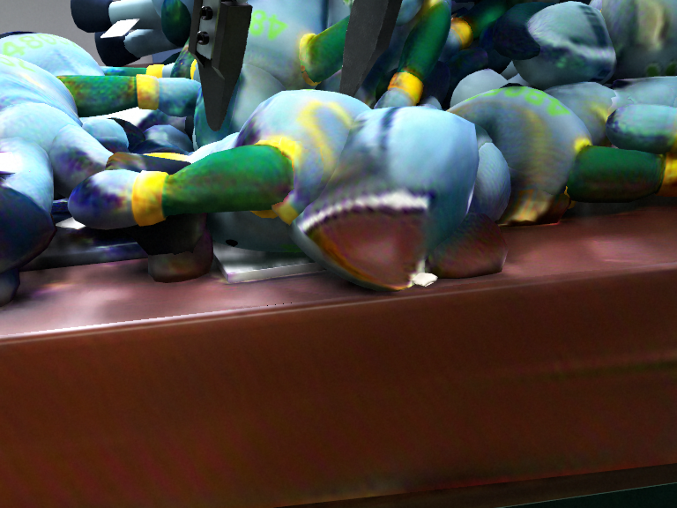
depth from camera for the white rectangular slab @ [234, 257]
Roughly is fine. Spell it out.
Thirty-two centimetres.

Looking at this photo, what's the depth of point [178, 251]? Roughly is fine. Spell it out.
Thirty-one centimetres.

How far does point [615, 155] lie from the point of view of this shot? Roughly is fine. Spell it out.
Thirty-five centimetres.

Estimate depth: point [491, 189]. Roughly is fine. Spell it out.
Thirty-two centimetres.

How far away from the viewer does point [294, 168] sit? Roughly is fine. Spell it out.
Twenty-eight centimetres.

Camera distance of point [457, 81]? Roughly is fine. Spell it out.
Forty-nine centimetres.

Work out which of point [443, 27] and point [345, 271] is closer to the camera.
Point [345, 271].

